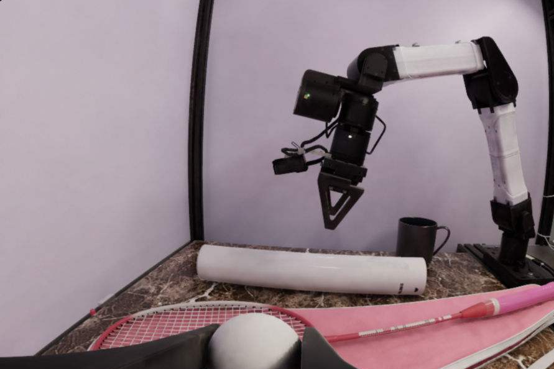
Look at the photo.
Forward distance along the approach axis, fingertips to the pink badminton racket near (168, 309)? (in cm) 26.0 cm
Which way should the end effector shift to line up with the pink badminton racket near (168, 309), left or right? left
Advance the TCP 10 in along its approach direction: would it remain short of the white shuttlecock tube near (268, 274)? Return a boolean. true
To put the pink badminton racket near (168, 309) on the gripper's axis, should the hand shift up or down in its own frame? down
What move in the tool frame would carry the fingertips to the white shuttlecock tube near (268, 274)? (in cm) 6.6 cm left / 14.2 cm down / 40.4 cm forward
